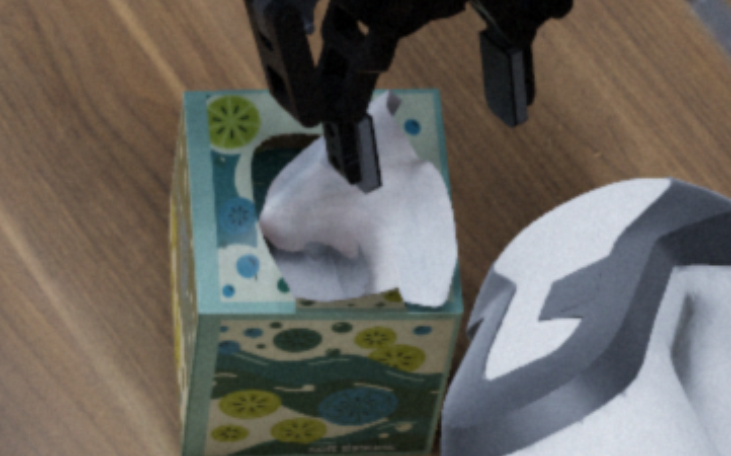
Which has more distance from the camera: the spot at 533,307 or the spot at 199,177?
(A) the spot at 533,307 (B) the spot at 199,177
B
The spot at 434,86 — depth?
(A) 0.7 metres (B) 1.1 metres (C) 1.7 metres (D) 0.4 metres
C
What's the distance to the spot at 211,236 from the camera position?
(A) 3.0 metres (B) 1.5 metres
B
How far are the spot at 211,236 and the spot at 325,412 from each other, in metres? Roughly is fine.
0.1 metres
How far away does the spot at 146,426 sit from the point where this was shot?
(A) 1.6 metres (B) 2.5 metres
A
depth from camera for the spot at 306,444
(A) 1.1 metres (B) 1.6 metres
B
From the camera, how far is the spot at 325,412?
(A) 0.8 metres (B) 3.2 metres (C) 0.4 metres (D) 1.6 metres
D
